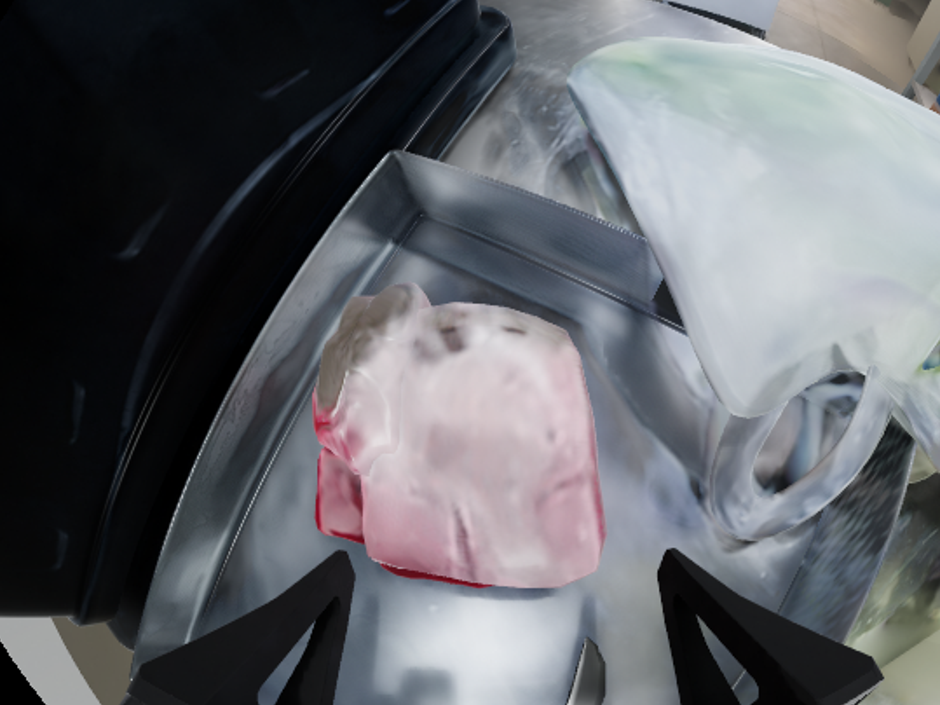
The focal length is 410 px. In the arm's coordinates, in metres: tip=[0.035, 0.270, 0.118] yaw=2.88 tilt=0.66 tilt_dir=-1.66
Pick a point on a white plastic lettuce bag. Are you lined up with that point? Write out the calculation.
White plastic lettuce bag: at (775, 206)
Where the gripper would land if it went straight down: (516, 553)
Error right in the picture: about 0.102 m
Error up in the picture: about 0.118 m
Picture right, in the arm's axes = (cos(yaw), sin(yaw)) = (cos(2.88), sin(2.88)) = (-0.966, 0.259)
Picture up, in the arm's axes = (-sin(yaw), cos(yaw)) = (-0.259, -0.966)
Move = error right * picture right + error up * picture up = 0.102 * (-0.966, 0.259) + 0.118 * (-0.259, -0.966) = (-0.129, -0.088) m
Goal = tip + move = (0.035, 0.270) + (-0.129, -0.088) = (-0.094, 0.182) m
Distance to move = sqrt((-0.129)^2 + (-0.088)^2) = 0.156 m
Lined up (within 0.02 m)? 0.156 >= 0.02, so no
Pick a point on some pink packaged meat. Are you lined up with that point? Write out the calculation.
Pink packaged meat: at (489, 468)
Where the gripper would land if it went straight down: (516, 553)
Error right in the picture: about -0.011 m
Error up in the picture: about 0.033 m
Picture right, in the arm's axes = (cos(yaw), sin(yaw)) = (cos(2.88), sin(2.88)) = (-0.966, 0.259)
Picture up, in the arm's axes = (-sin(yaw), cos(yaw)) = (-0.259, -0.966)
Move = error right * picture right + error up * picture up = -0.011 * (-0.966, 0.259) + 0.033 * (-0.259, -0.966) = (0.002, -0.035) m
Goal = tip + move = (0.035, 0.270) + (0.002, -0.035) = (0.037, 0.235) m
Distance to move = sqrt(0.002^2 + (-0.035)^2) = 0.035 m
Lined up (within 0.02 m)? 0.035 >= 0.02, so no
